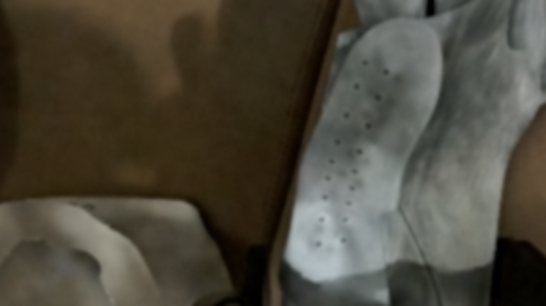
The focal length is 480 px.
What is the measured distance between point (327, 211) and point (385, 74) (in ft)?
0.14

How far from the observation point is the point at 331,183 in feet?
0.47

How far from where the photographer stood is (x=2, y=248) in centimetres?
27.1

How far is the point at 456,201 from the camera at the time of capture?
13.9 cm

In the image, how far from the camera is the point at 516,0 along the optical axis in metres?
0.13

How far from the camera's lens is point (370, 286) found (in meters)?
0.15

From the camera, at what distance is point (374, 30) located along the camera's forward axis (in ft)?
0.43

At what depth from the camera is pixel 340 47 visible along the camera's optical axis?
0.14 m

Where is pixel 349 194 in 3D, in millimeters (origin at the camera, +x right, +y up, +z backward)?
(24, -12, -141)

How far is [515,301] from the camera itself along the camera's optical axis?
0.479ft

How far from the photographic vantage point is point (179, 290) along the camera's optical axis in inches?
12.79

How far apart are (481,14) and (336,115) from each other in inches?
1.91

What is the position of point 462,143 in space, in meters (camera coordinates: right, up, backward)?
(0.057, 0.003, -0.140)

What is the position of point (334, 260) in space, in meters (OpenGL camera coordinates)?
(0.020, -0.033, -0.146)

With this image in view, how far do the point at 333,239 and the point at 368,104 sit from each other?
0.140 feet
